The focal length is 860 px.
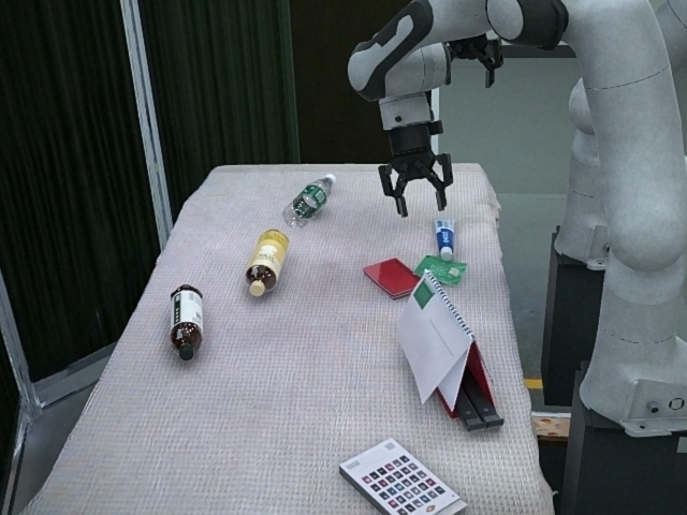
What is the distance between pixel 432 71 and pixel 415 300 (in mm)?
397

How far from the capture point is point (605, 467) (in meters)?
1.348

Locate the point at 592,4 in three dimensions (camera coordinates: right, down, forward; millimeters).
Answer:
(315, -320, 1093)

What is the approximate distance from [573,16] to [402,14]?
326 mm

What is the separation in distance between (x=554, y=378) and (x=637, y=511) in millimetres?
520

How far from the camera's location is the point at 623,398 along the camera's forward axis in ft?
4.206

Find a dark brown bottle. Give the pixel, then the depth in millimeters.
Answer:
(190, 303), 1564 millimeters

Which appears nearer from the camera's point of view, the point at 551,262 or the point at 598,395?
the point at 598,395

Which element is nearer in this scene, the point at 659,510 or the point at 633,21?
the point at 633,21

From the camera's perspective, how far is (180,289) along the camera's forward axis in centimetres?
160.7

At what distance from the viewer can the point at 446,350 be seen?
4.303 ft

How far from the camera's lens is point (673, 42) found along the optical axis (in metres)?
1.489

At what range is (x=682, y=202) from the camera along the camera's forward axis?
1.109 m

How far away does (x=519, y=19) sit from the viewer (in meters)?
1.104

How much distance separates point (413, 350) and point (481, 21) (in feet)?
1.718

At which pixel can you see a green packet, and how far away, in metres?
(448,269), 1.725 metres

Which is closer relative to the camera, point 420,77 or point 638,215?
point 638,215

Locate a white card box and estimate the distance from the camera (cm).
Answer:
(408, 489), 118.3 cm

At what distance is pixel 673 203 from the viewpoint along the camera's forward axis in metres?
1.100

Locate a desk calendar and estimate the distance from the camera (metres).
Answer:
(448, 338), 1.320 metres

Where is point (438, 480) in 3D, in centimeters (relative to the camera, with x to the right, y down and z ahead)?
(13.2, 30.9, 119.7)
